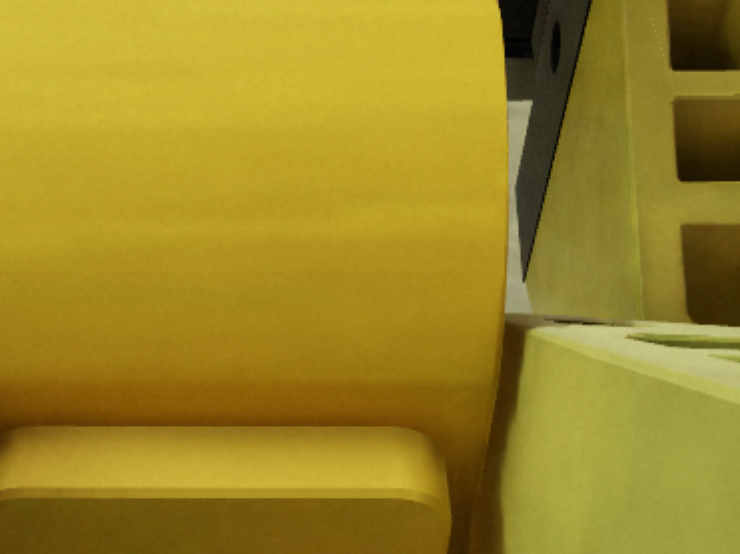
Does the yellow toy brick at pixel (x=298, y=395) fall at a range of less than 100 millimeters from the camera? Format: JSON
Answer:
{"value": true}
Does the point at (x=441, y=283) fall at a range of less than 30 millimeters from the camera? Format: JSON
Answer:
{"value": false}
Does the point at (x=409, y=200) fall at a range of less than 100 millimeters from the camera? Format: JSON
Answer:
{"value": true}
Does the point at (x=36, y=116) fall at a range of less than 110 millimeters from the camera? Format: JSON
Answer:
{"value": true}
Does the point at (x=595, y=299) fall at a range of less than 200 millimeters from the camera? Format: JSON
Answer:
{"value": true}
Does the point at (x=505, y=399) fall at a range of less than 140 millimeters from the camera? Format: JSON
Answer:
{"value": true}
